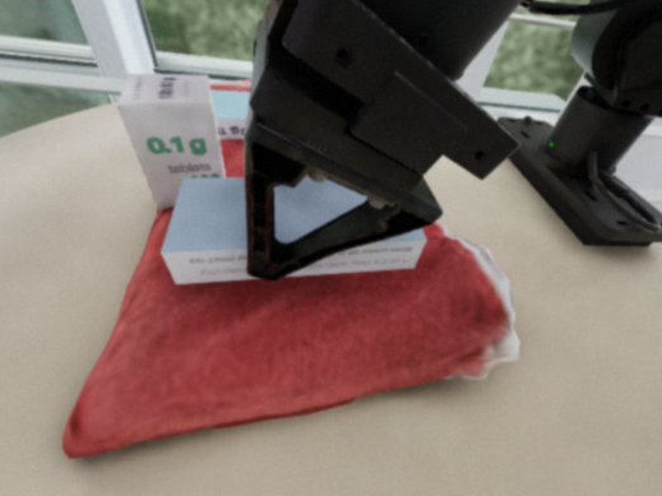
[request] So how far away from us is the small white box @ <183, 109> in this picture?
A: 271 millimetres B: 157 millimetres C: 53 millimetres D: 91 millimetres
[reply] B
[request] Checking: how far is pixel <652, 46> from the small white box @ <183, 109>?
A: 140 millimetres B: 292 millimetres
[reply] B
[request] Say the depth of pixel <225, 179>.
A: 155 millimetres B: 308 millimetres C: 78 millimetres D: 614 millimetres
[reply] A
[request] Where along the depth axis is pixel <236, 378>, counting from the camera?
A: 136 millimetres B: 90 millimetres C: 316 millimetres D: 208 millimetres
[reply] A
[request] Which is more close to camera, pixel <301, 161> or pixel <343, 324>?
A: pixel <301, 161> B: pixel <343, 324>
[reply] A
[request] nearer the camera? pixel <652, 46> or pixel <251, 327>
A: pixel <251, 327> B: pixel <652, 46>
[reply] A
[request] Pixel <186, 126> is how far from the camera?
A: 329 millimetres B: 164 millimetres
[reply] B
